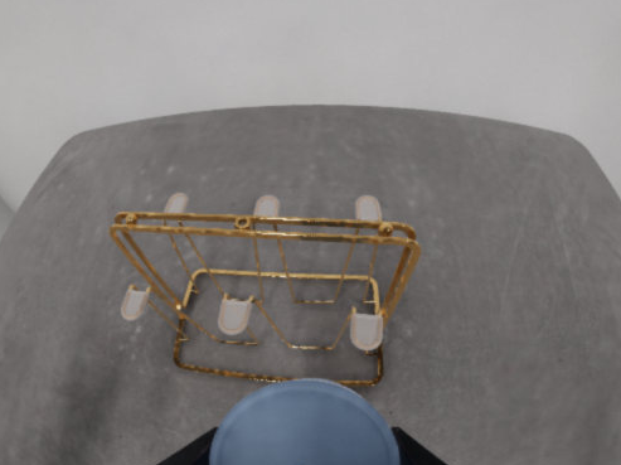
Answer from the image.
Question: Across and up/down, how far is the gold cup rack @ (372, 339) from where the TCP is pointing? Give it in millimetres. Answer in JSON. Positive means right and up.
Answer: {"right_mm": 37, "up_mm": 11}

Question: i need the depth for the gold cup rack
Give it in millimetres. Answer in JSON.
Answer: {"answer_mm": 174}

